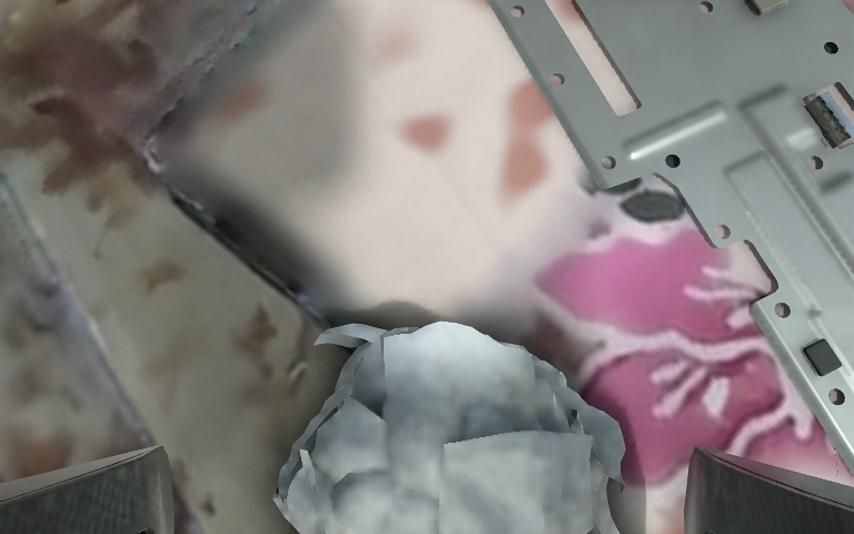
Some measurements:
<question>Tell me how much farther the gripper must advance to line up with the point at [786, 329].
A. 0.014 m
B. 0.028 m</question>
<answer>B.</answer>
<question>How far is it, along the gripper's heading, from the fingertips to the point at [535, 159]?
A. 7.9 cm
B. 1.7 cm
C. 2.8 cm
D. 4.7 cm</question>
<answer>D.</answer>
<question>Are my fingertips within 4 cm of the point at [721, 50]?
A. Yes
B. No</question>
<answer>B.</answer>
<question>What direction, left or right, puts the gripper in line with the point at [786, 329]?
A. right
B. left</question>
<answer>A.</answer>
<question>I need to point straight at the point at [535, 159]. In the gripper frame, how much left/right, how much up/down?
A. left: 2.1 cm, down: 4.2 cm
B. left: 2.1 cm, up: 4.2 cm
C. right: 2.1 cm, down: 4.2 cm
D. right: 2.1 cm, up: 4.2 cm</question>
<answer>D.</answer>
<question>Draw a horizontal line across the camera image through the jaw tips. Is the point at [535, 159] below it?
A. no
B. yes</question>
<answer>A.</answer>
